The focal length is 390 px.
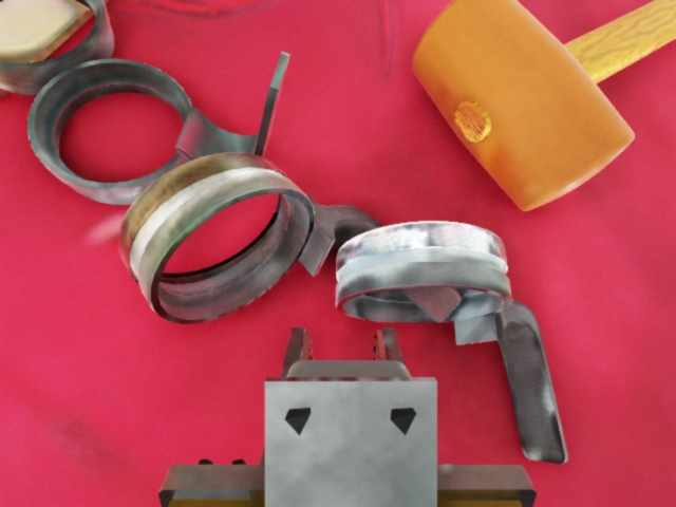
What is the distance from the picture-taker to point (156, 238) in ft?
0.397

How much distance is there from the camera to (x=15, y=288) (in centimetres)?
16.9

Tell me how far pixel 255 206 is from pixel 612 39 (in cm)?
24.0

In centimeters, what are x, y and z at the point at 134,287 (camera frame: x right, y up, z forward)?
(-9.4, -1.6, 17.9)

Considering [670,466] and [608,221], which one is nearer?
[670,466]

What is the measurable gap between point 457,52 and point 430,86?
0.025 metres

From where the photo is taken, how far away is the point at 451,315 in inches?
7.37

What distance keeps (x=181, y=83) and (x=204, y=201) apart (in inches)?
5.14

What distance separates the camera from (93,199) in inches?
7.30

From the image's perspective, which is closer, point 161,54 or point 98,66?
point 98,66

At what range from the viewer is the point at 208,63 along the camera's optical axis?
0.730ft

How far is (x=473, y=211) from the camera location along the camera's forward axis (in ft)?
0.741

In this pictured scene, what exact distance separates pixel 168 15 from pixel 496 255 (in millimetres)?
228

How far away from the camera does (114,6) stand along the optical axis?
0.729 ft

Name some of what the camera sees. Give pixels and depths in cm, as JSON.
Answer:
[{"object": "dark grey collar", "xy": [76, 88], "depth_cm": 19.1}, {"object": "orange mallet", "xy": [546, 125], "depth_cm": 18.0}]

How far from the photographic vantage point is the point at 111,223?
0.185 meters

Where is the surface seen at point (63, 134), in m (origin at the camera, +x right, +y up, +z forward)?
(-0.137, 0.060, 0.194)

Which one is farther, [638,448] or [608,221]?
[608,221]
